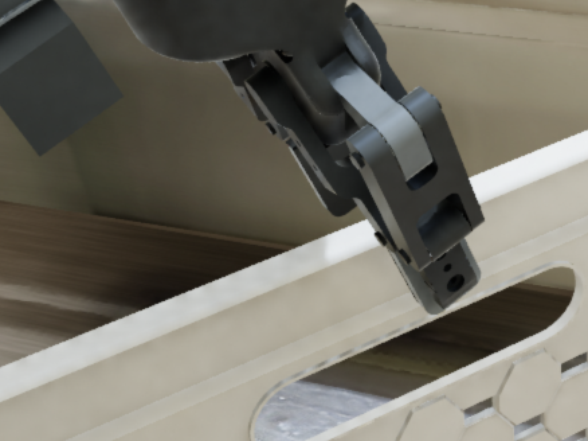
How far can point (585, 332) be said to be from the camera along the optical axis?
0.556 meters

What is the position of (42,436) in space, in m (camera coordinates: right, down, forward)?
(-0.080, 0.068, 0.455)

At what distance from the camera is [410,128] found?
36.6 centimetres

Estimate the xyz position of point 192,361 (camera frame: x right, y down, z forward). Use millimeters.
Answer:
(-33, 46, 469)

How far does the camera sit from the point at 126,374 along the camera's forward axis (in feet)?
1.505

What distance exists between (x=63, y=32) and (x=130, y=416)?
0.174m

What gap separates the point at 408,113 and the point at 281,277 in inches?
4.58

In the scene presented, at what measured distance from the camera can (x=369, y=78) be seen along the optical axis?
1.243ft

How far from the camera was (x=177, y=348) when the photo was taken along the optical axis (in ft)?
1.521

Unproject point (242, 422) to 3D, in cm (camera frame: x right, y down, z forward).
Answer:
(-1.8, 6.9, 49.1)

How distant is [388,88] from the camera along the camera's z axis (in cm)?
41.0

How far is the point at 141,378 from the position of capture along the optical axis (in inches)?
18.21

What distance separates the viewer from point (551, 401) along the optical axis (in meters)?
0.566

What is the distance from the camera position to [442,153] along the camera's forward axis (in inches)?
14.87
